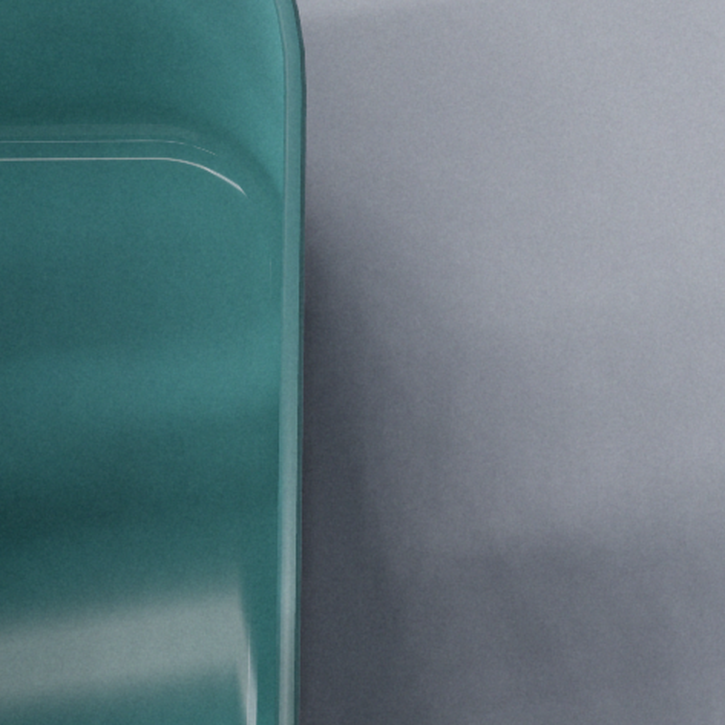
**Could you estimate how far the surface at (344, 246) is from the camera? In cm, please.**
30.6 centimeters.

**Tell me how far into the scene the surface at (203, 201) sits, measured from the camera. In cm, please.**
30.6 centimeters.

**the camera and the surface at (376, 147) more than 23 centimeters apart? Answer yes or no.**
Yes.

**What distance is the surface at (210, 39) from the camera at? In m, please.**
0.238 meters.

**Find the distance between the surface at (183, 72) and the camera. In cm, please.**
26.9 centimeters.

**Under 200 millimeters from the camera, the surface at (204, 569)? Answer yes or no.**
No.

